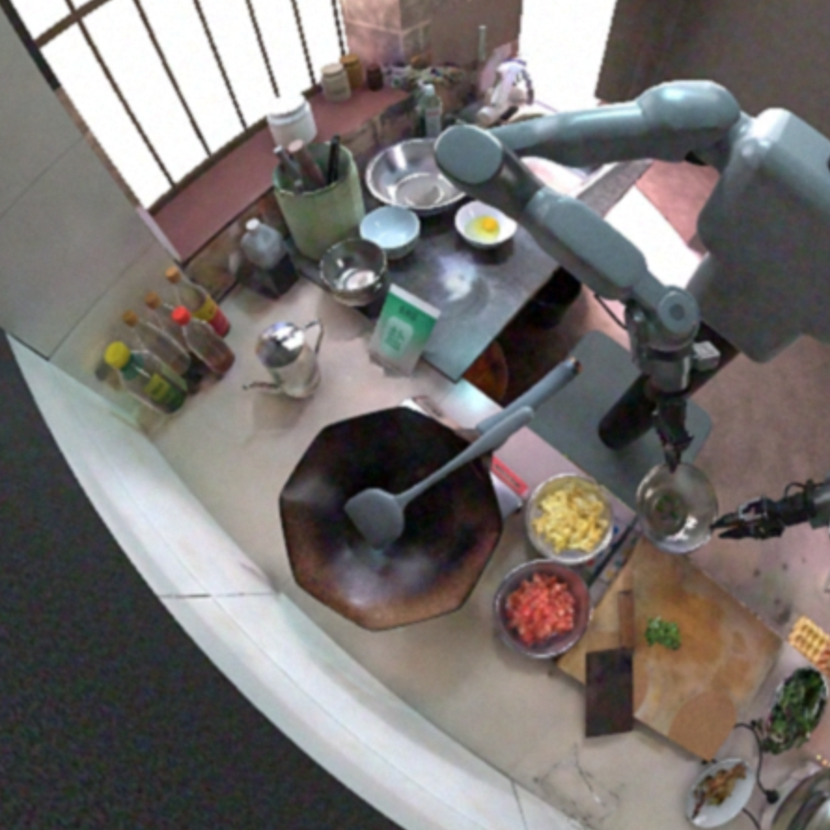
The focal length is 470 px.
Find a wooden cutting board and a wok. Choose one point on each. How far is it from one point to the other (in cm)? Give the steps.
Wooden cutting board: at (720, 674), depth ≈ 76.0 cm
Wok: at (465, 519), depth ≈ 72.8 cm
Gap in the image plane ≈ 64.4 cm
Depth gap = 76.0 - 72.8 = 3.2 cm
Total distance = √(gap in the image plane² + depth gap²) = √(64.4² + 3.2²) = 64.5 cm
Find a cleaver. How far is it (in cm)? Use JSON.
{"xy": [603, 666], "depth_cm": 78.0}
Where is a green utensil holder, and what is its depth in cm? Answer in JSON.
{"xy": [332, 202], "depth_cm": 90.3}
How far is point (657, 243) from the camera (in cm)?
202.6
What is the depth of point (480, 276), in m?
1.062
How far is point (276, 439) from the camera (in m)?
0.967
